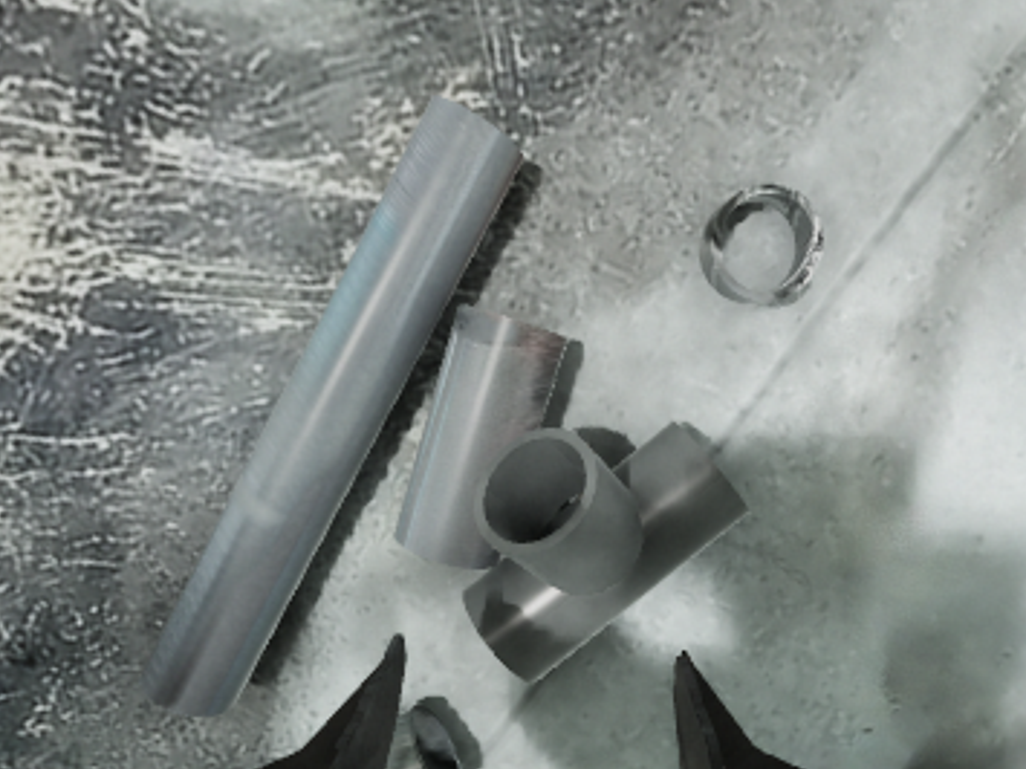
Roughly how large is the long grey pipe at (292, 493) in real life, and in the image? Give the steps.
Real size: about 14.2 cm
Edges: (181, 713), (482, 119)
Size in the image = sqrt((482 - 181)^2 + (713 - 119)^2) = 666 px
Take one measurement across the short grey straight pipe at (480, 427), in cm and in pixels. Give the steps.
Real size: about 5.3 cm
Edges: (439, 563), (514, 318)
Size in the image = sqrt((514 - 439)^2 + (563 - 318)^2) = 256 px
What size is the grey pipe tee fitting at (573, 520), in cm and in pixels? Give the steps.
Real size: about 6.2 cm
Edges: (465, 607), (687, 431)
Size in the image = sqrt((687 - 465)^2 + (607 - 431)^2) = 283 px
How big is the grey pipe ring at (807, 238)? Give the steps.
Real size: about 2.5 cm
Edges: (722, 205), (803, 286)
Size in the image = sqrt((803 - 722)^2 + (286 - 205)^2) = 115 px
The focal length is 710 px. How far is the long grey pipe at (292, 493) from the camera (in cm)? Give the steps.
Depth = focal length * real size / size in the image = 710 * 14.2 / 666 = 15.1 cm
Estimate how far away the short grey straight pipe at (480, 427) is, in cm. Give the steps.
Depth = focal length * real size / size in the image = 710 * 5.3 / 256 = 14.7 cm
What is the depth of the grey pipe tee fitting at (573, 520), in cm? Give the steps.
Depth = focal length * real size / size in the image = 710 * 6.2 / 283 = 15.6 cm
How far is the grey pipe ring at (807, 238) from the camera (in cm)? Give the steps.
Depth = focal length * real size / size in the image = 710 * 2.5 / 115 = 15.4 cm
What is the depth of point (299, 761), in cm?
8.6
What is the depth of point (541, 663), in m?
0.156
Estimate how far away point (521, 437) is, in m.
0.144
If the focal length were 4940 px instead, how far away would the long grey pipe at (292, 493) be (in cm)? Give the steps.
Depth = focal length * real size / size in the image = 4940 * 14.2 / 666 = 105.3 cm
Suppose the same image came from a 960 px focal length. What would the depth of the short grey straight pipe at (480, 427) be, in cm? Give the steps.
Depth = focal length * real size / size in the image = 960 * 5.3 / 256 = 19.9 cm
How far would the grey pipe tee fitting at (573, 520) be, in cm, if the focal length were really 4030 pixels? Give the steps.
Depth = focal length * real size / size in the image = 4030 * 6.2 / 283 = 88.3 cm
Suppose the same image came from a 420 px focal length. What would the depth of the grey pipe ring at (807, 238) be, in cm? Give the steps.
Depth = focal length * real size / size in the image = 420 * 2.5 / 115 = 9.1 cm
